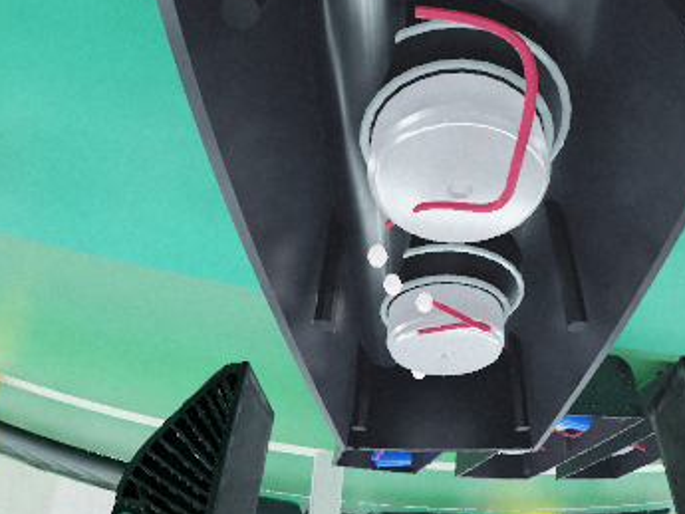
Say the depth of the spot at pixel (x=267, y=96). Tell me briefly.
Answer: 102 mm.
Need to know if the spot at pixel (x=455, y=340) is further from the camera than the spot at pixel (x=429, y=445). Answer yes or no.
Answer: no
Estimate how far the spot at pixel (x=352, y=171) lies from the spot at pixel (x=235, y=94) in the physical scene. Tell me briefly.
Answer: Close to 54 mm.
